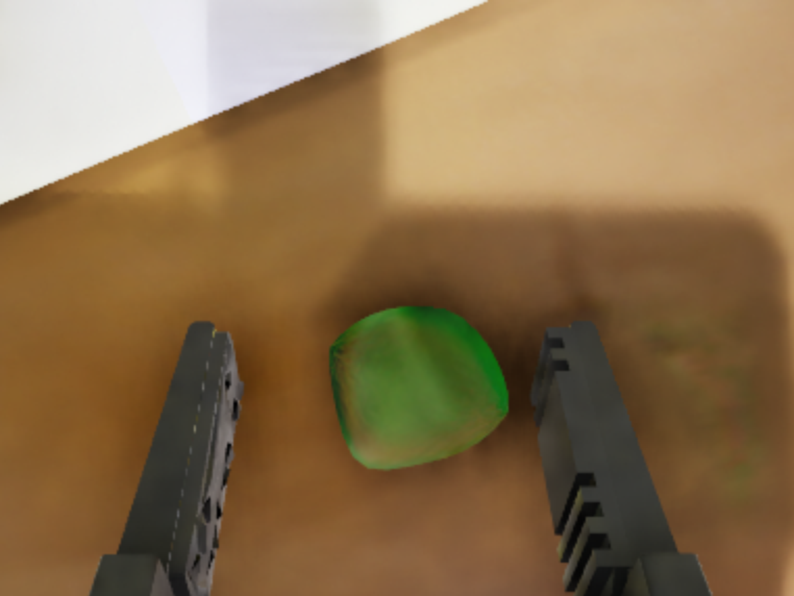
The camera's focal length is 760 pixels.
How close are the fingertips to the spot at pixel (259, 51), distance-wise?
1. 57 millimeters
2. 111 millimeters
3. 416 millimeters
4. 215 millimeters
1
distance from camera to the spot at pixel (380, 171)?
1. 132 millimeters
2. 339 millimeters
3. 212 millimeters
4. 82 millimeters
1
